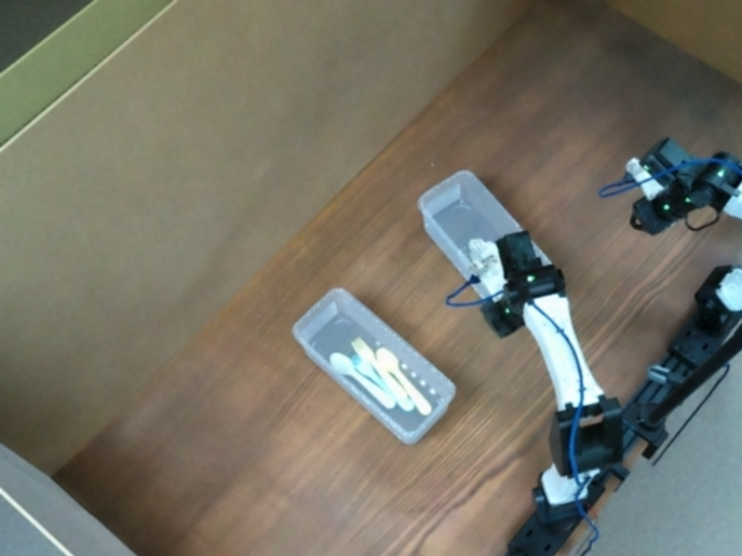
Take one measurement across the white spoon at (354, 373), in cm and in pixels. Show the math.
Physical span ≈ 15.9 cm
Edges: (330, 355), (395, 403)
Apparent span = √((395 − 330)² + (403 − 355)²) = 81 px
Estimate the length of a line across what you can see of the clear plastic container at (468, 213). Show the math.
Physical span ≈ 15.1 cm
Edges: (436, 245), (492, 196)
Apparent span = √((492 − 436)² + (245 − 196)²) = 74 px
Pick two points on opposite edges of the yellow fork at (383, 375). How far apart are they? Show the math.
Physical span ≈ 15.9 cm
Edges: (354, 340), (404, 400)
Apparent span = √((404 − 354)² + (400 − 340)²) = 78 px
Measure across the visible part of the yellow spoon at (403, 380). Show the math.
Physical span ≈ 16.1 cm
Edges: (378, 349), (430, 412)
Apparent span = √((430 − 378)² + (412 − 349)²) = 82 px
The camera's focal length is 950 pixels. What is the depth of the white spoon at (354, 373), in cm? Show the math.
Distance from the camera = focal length × physical span ÷ apparent span = 950 × 15.9 ÷ 81 = 186.5 cm
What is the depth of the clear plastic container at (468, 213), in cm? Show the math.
Distance from the camera = focal length × physical span ÷ apparent span = 950 × 15.1 ÷ 74 = 193.9 cm
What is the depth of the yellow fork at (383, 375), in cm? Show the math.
Distance from the camera = focal length × physical span ÷ apparent span = 950 × 15.9 ÷ 78 = 193.7 cm
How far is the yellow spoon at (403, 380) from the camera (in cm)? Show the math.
Distance from the camera = focal length × physical span ÷ apparent span = 950 × 16.1 ÷ 82 = 186.5 cm
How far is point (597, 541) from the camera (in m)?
2.445
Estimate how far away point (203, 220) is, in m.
1.636
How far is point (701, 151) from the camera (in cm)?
205.4
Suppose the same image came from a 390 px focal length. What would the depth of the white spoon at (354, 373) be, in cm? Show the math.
Distance from the camera = focal length × physical span ÷ apparent span = 390 × 15.9 ÷ 81 = 76.6 cm
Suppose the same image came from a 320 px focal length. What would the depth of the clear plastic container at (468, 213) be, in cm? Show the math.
Distance from the camera = focal length × physical span ÷ apparent span = 320 × 15.1 ÷ 74 = 65.3 cm
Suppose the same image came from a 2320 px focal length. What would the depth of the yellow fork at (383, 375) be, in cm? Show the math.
Distance from the camera = focal length × physical span ÷ apparent span = 2320 × 15.9 ÷ 78 = 472.9 cm
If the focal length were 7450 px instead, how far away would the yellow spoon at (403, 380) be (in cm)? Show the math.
Distance from the camera = focal length × physical span ÷ apparent span = 7450 × 16.1 ÷ 82 = 1462.7 cm
